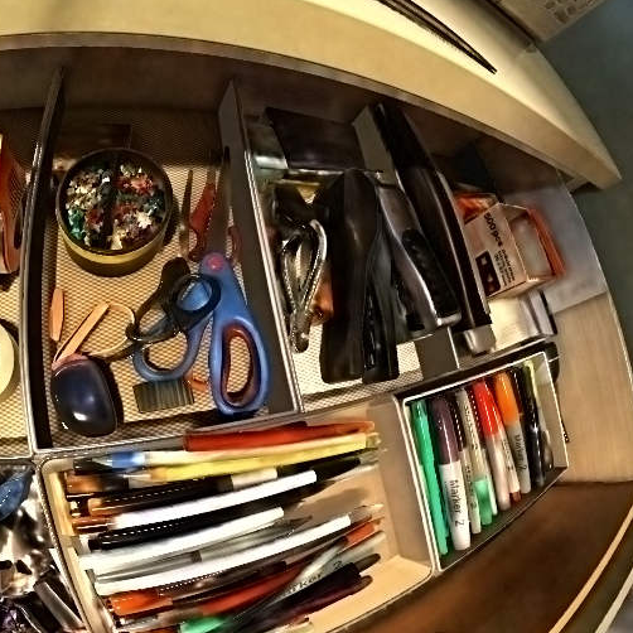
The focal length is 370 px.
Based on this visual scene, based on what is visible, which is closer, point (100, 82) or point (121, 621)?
point (121, 621)

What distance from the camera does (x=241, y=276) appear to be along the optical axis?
0.925ft

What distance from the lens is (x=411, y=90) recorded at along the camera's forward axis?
0.170 m

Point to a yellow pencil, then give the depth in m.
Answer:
[261,462], 0.209 m

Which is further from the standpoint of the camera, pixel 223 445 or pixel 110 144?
pixel 110 144

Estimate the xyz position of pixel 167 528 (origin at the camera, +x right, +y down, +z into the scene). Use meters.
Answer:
(-0.082, 0.119, 0.174)

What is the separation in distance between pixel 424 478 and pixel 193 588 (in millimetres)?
182

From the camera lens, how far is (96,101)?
25.6cm

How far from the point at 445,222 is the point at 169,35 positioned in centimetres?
25.7

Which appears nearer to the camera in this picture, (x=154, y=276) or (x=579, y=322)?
(x=154, y=276)

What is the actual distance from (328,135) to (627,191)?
1.228ft

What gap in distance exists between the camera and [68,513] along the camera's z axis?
0.527 ft

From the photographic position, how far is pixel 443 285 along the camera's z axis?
280 mm

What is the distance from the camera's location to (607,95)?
1.047 ft

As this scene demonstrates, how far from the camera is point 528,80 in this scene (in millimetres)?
228

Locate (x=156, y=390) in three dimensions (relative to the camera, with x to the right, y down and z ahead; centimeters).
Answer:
(-10.1, 4.8, 22.1)

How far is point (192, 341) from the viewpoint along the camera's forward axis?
0.753ft

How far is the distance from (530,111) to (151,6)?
234 millimetres

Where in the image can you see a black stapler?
[367,307]
